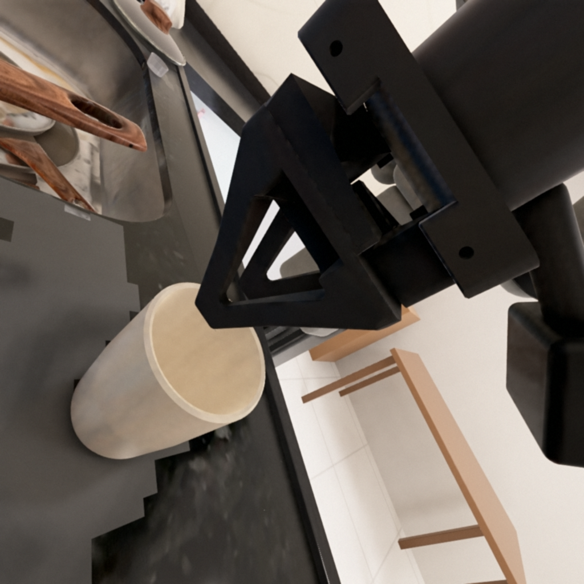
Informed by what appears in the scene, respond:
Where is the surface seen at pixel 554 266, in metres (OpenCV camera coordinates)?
(0.079, -0.008, 0.086)

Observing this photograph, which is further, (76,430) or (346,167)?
(76,430)

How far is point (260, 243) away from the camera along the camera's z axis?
144 mm

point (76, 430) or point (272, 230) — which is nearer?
point (272, 230)

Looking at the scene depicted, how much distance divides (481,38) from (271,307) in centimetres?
8.8

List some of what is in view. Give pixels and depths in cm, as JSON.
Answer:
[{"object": "saucepan", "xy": [20, 86], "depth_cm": 15.1}, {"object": "pot lid", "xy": [142, 19], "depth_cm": 60.1}, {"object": "white mug", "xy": [212, 372], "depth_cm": 21.2}]

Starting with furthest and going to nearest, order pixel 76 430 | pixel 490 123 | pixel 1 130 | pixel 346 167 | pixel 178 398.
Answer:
1. pixel 1 130
2. pixel 76 430
3. pixel 178 398
4. pixel 346 167
5. pixel 490 123

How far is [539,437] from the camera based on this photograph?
91mm

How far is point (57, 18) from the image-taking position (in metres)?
0.536

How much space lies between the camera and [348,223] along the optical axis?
0.233 feet

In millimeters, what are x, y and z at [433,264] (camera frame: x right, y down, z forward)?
(37, -7, 74)

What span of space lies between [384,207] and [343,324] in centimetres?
8.2

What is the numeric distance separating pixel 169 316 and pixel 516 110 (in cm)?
19.4

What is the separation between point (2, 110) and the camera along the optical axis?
1.293 ft

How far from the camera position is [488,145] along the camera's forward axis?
67mm

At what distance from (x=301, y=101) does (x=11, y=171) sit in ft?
1.629

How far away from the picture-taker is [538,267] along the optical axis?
89mm

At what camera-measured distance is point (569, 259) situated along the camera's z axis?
3.29 inches
